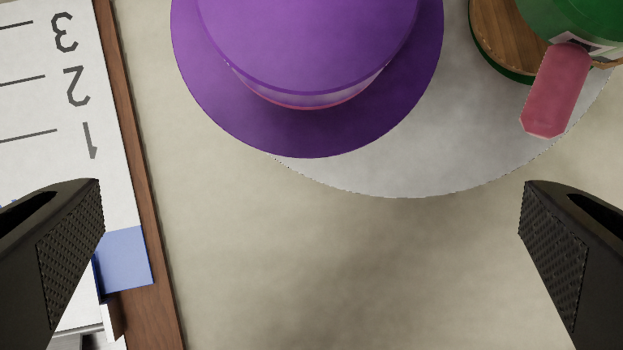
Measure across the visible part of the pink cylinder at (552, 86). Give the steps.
True span ≈ 1.3 cm
Endpoints: (534, 79), (578, 97)
Apparent span = √((578 − 534)² + (97 − 79)²) = 48 px
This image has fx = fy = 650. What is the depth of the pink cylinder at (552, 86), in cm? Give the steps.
Depth = focal length × true span ÷ apparent span = 650 × 1.3 ÷ 48 = 17.6 cm
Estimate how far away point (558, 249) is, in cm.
9.2
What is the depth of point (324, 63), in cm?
13.8
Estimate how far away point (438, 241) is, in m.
0.333
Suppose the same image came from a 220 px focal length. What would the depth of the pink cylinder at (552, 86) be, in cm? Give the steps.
Depth = focal length × true span ÷ apparent span = 220 × 1.3 ÷ 48 = 6.0 cm
